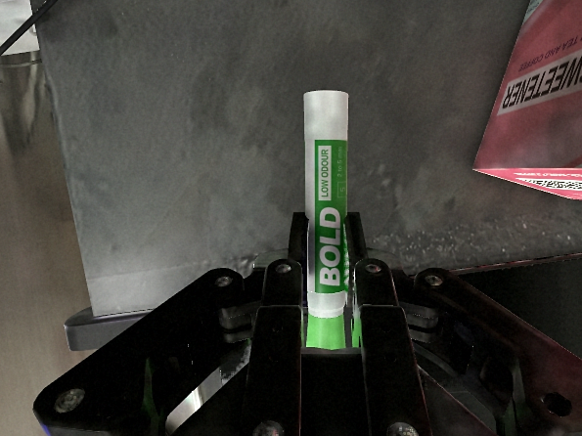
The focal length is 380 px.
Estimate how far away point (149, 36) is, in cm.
24.4
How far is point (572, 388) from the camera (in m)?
0.09
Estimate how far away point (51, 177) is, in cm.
118.7
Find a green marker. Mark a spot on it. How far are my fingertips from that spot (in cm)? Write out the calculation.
Where the fingertips would meet: pixel (325, 231), depth: about 17.1 cm
Green marker: pixel (318, 180), depth: about 15.5 cm
Forward = object depth - fingertip depth = 15.5 - 17.1 = -1.6 cm
Right of the fingertips: about -0.3 cm
Down from the fingertips: about -2.2 cm
Total distance = sqrt(forward^2 + right^2 + down^2) = sqrt((-1.6)^2 + (-0.3)^2 + (-2.2)^2) = 2.7 cm
